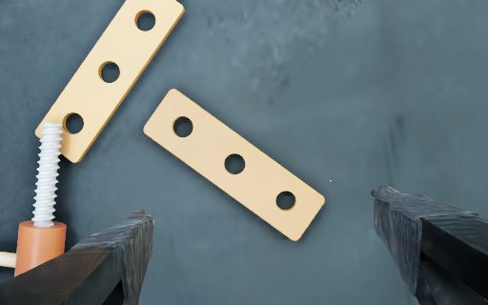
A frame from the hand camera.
Input: In the real world, how wide is the light orange strip seen at <257, 179> (centimetres)?
Output: 3
Input: So how far away from us is the light orange strip seen at <257, 179> in this picture (centimetres)?
Output: 28
Input: How long is the light orange strip seen at <257, 179> physically (centimetres)?
Output: 11
Input: How far from the light orange strip seen at <257, 179> is the vice screw seen at <49, 235> (centimetres)?
Output: 12
